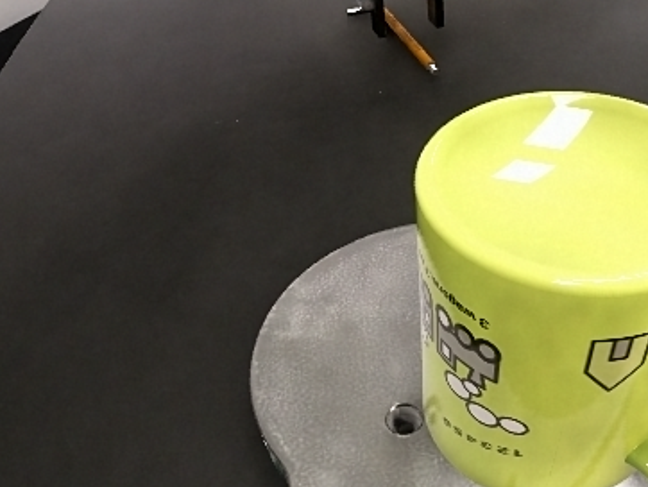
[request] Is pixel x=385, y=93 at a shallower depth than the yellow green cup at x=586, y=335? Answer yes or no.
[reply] No.
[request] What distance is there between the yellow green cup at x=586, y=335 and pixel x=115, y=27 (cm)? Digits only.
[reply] 63
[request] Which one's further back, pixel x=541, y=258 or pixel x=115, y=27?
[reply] pixel x=115, y=27
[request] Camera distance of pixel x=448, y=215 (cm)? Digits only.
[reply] 14
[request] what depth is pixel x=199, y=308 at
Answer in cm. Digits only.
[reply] 29
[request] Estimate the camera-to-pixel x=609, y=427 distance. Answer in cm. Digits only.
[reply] 15
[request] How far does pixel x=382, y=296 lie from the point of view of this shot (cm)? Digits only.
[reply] 26
